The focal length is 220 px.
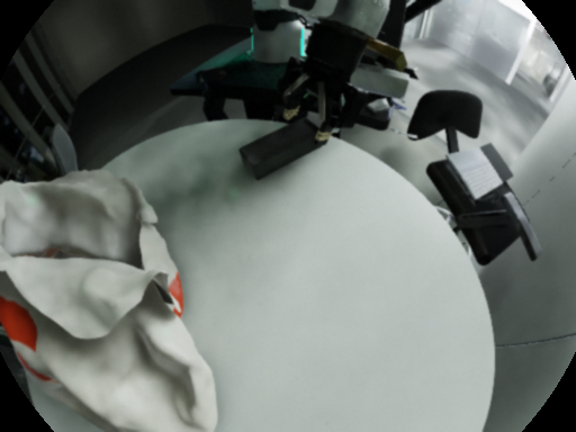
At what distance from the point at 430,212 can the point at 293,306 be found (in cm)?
23.3

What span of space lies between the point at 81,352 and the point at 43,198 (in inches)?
7.61

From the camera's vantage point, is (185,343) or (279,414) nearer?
(185,343)

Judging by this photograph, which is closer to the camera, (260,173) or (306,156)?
(260,173)

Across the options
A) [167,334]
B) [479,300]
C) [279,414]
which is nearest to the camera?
[167,334]

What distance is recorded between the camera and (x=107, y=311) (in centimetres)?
9.5

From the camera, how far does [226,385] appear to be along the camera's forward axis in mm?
185

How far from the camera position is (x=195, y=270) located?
0.253 meters

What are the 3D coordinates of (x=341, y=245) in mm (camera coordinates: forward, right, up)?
(260, 65, -36)

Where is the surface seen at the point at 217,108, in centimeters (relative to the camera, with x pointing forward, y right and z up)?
(48.2, -17.5, 26.8)

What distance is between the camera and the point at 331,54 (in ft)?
0.693

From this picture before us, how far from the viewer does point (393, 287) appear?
229 millimetres

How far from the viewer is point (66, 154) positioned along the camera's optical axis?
95.2 cm

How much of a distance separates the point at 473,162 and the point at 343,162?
0.825 metres

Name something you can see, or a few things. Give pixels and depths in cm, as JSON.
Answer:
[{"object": "dark grey rectangular block", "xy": [298, 141], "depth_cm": 30.9}, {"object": "black seat", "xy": [496, 217], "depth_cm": 43.5}]

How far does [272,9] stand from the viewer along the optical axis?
33.0 centimetres

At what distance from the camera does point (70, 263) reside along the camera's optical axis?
0.110 meters

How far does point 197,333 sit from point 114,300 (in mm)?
146
